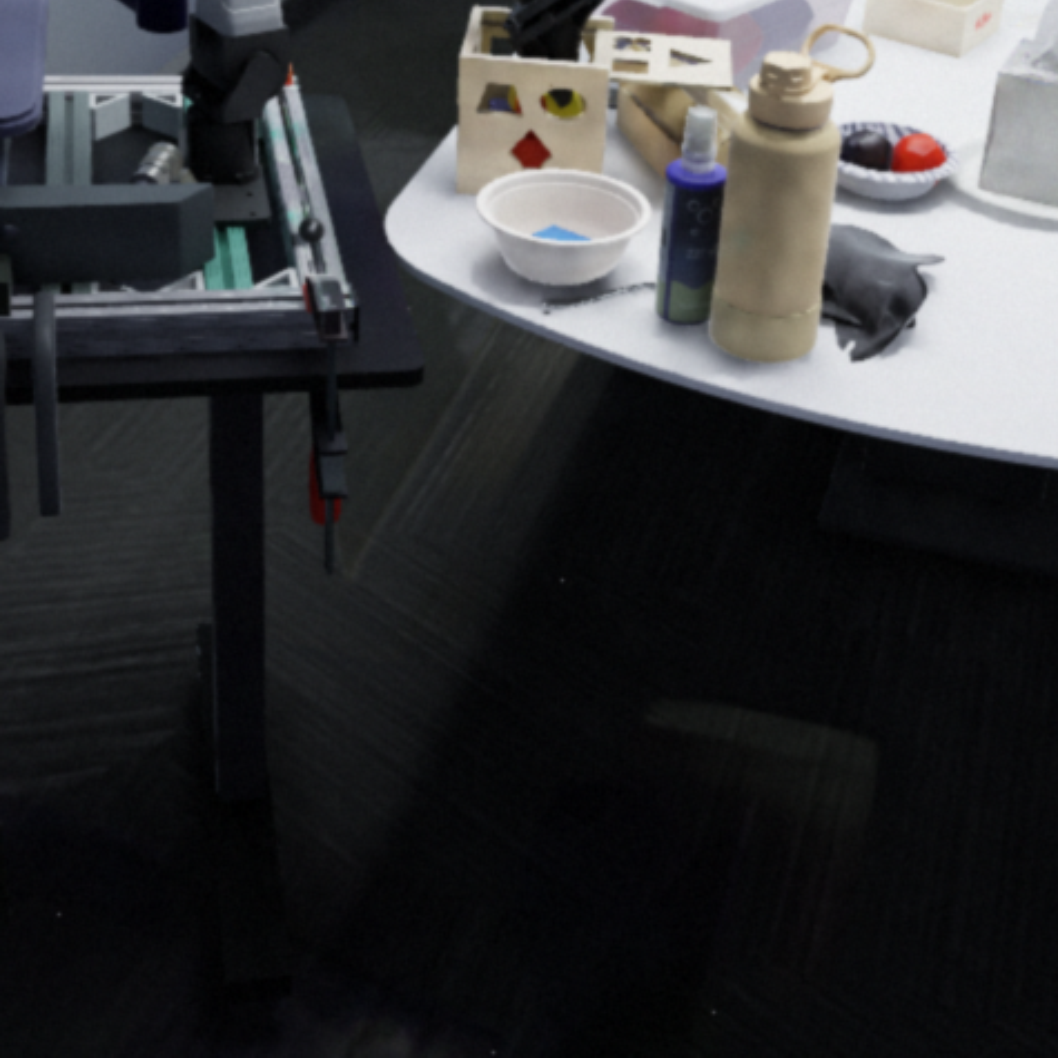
narrower than 0.2 metres, the tan bottle at x=774, y=192?
A. Yes
B. No
A
Give me the range from the camera to the light wooden box at x=954, y=16.
A. 2.3 metres
B. 1.2 metres
A
Need the farther of the wooden shape sorter cube and the tan bottle at x=774, y=192 from the camera.
A. the tan bottle
B. the wooden shape sorter cube
B
